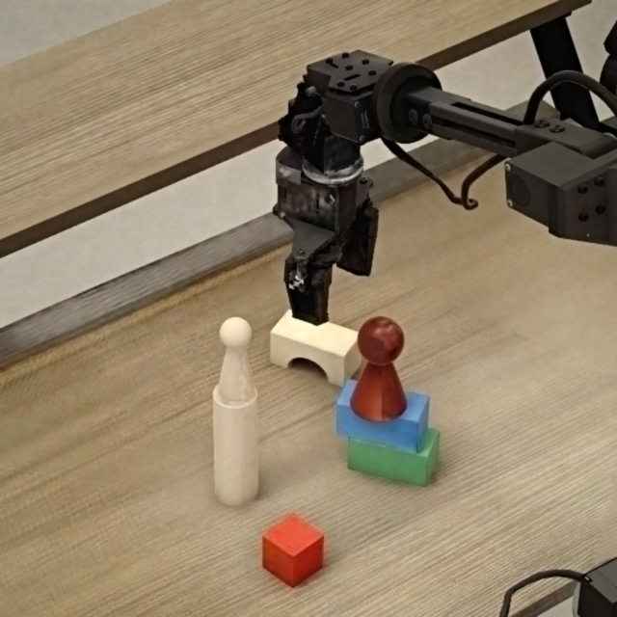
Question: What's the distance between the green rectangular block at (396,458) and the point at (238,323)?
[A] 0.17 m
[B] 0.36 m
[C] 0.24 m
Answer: A

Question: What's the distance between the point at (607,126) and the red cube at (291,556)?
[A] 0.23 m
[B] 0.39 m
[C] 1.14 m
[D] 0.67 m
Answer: B

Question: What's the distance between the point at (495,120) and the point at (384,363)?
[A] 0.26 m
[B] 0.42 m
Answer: A

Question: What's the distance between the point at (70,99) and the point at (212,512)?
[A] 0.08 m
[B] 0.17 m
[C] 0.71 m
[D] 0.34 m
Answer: D

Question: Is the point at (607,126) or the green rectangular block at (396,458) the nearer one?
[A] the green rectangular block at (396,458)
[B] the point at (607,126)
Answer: B

